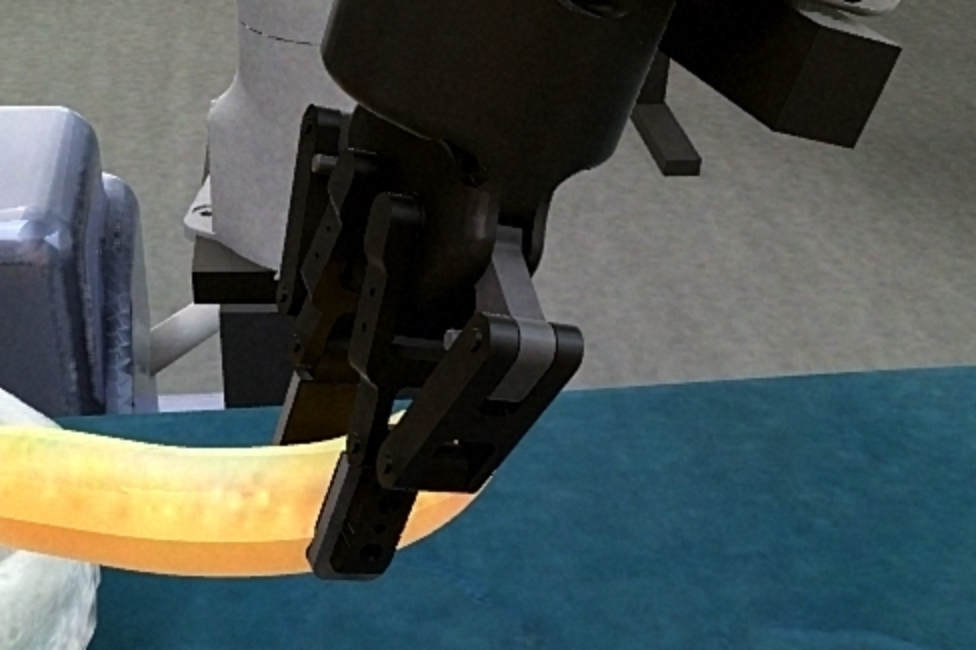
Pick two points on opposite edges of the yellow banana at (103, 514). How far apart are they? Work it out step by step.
Physical size ≈ 3.6 cm
Endpoints: (102, 565), (106, 436)
Apparent size = √((106 - 102)² + (565 - 436)²) = 129 px
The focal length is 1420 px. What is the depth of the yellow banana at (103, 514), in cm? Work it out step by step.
Depth = focal length × physical size / apparent size = 1420 × 3.6 / 129 = 39.6 cm
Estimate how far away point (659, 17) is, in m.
0.313
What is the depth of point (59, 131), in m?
0.968
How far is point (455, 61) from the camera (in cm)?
30.2
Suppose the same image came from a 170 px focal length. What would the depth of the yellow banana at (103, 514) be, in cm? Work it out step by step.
Depth = focal length × physical size / apparent size = 170 × 3.6 / 129 = 4.7 cm
